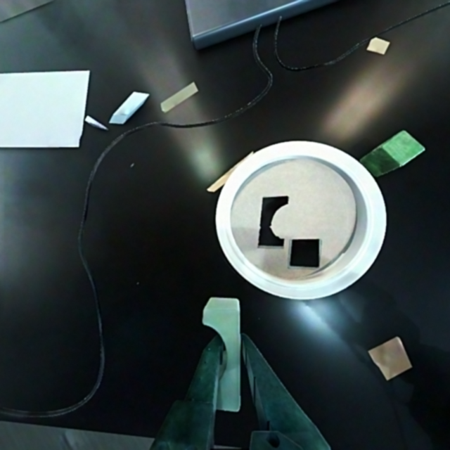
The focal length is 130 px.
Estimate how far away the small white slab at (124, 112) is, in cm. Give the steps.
Physical size ≈ 6.9 cm
Endpoints: (115, 123), (142, 93)
Apparent size = √((142 − 115)² + (123 − 93)²) = 40 px
Depth = focal length × physical size / apparent size = 130 × 6.9 / 40 = 22.4 cm
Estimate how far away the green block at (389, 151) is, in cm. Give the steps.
Physical size ≈ 3.1 cm
Endpoints: (383, 142), (400, 166)
Apparent size = √((400 − 383)² + (166 − 142)²) = 29 px
Depth = focal length × physical size / apparent size = 130 × 3.1 / 29 = 13.9 cm
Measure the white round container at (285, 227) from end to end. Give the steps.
Physical size ≈ 17.7 cm
Endpoints: (220, 193), (380, 246)
Apparent size = √((380 − 220)² + (246 − 193)²) = 169 px
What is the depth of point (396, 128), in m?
0.17
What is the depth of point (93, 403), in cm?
19.3
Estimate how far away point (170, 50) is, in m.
0.23
